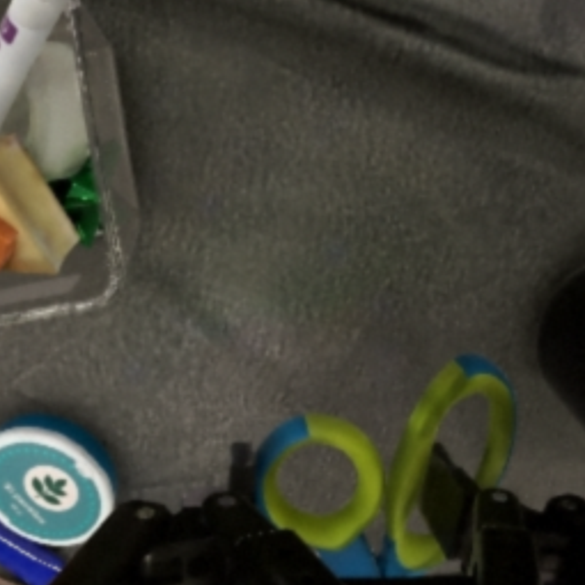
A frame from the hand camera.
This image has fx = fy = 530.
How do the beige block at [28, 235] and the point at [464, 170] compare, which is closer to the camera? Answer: the beige block at [28, 235]
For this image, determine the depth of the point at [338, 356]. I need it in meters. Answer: 0.247 m
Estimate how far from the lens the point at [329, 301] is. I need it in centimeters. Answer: 23.8 cm
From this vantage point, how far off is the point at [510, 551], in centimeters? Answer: 8.5 cm
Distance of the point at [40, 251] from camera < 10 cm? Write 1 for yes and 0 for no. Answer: 0
